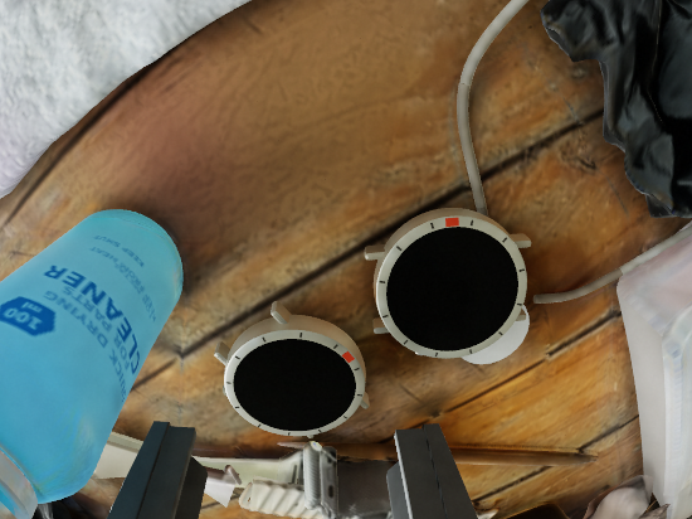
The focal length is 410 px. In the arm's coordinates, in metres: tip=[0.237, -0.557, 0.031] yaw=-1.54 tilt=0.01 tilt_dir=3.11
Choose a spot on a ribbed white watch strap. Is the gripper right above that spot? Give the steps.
Ribbed white watch strap: at (278, 503)
Where the gripper would land: (297, 399)
Offset right in the picture ≈ -0.011 m
Offset up in the picture ≈ -0.070 m
Picture right, in the arm's axes = (cos(yaw), sin(yaw)) = (cos(-1.54), sin(-1.54)) = (0.031, -1.000)
Picture up, in the arm's axes = (-sin(yaw), cos(yaw)) = (1.000, 0.031)
Move = offset right * picture right + offset up * picture up = -0.011 * (0.031, -1.000) + (-0.070) * (1.000, 0.031) = (-0.070, 0.009) m
New position = tip + move = (0.237, -0.557) + (-0.070, 0.009) = (0.167, -0.548) m
Distance to move = sqrt((-0.070)^2 + 0.009^2) = 0.071 m
Lined up (within 0.02 m)? 0.071 >= 0.02, so no
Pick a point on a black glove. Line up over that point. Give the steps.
Black glove: at (673, 22)
Where the gripper would land: (297, 399)
Offset right in the picture ≈ 0.099 m
Offset up in the picture ≈ 0.126 m
Picture right, in the arm's axes = (cos(yaw), sin(yaw)) = (cos(-1.54), sin(-1.54)) = (0.031, -1.000)
Picture up, in the arm's axes = (-sin(yaw), cos(yaw)) = (1.000, 0.031)
Move = offset right * picture right + offset up * picture up = 0.099 * (0.031, -1.000) + 0.126 * (1.000, 0.031) = (0.129, -0.095) m
New position = tip + move = (0.237, -0.557) + (0.129, -0.095) = (0.366, -0.652) m
Distance to move = sqrt(0.129^2 + (-0.095)^2) = 0.160 m
Lined up before moving (within 0.02 m)? 0.160 >= 0.02, so no
